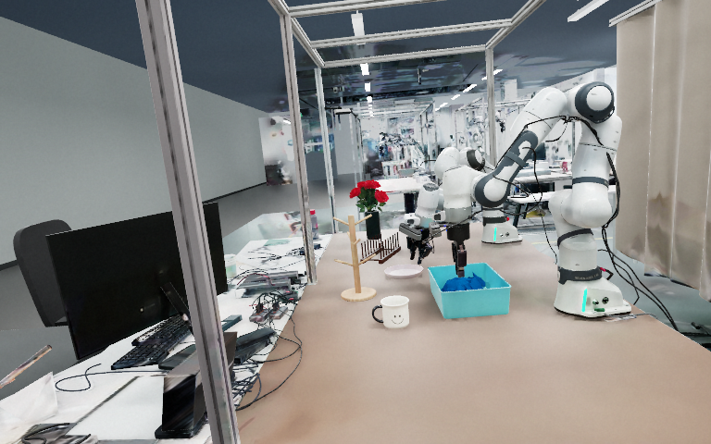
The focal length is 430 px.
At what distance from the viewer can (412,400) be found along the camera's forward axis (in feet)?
3.330

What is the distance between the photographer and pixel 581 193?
1293mm

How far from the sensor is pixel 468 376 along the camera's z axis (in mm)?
1100

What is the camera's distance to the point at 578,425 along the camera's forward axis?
0.877 metres

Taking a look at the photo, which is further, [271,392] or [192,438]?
[271,392]

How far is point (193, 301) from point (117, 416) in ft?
1.738

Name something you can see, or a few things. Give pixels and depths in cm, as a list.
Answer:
- white mug [392, 308]: 140.4 cm

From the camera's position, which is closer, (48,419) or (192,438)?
(192,438)

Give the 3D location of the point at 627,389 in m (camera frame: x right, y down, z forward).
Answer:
(0.622, 0.385, 0.982)

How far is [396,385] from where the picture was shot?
42.85 inches

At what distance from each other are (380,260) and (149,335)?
1153 mm

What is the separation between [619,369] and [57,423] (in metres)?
1.402

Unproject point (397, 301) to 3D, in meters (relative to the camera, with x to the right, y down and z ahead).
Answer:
(0.146, 0.274, 1.485)

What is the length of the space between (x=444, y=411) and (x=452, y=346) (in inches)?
12.58

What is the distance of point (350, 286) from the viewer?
6.304ft

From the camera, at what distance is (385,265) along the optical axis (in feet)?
7.277

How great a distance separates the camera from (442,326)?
140.8 cm

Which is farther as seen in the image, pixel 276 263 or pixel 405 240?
pixel 405 240
